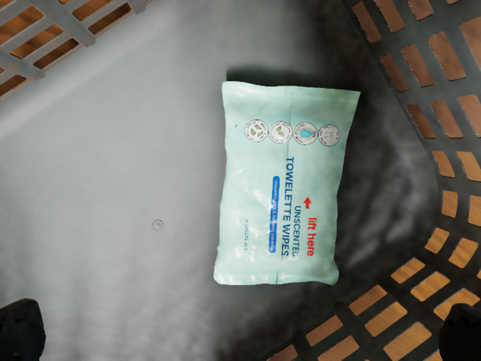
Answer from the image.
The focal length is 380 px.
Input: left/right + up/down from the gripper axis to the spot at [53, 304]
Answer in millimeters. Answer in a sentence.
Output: It's 132 millimetres left and 115 millimetres down in the gripper's frame.
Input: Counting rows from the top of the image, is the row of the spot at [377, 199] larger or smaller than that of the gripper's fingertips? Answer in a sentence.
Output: The row number is smaller for the spot at [377, 199].
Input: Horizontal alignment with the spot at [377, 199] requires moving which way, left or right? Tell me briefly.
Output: Right, as far as I can tell.
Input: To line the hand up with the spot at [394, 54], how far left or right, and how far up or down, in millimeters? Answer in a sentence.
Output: You'd go 86 millimetres right and 46 millimetres up.
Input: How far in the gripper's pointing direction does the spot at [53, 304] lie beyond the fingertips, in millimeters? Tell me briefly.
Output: Estimated 135 millimetres.
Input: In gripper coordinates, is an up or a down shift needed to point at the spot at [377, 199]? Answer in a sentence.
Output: To aim directly at the spot at [377, 199], the end effector must shift, in its own frame, down.
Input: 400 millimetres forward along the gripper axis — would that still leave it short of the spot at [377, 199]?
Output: Nope.
